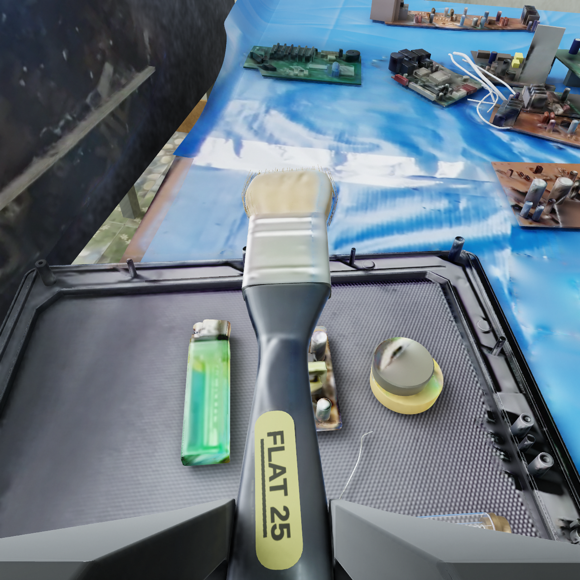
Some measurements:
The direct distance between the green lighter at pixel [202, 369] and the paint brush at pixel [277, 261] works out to 5.2 inches.
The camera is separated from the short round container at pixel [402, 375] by 9.8 inches.
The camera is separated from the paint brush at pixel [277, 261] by 5.9 inches.
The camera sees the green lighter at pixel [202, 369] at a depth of 10.3 inches.
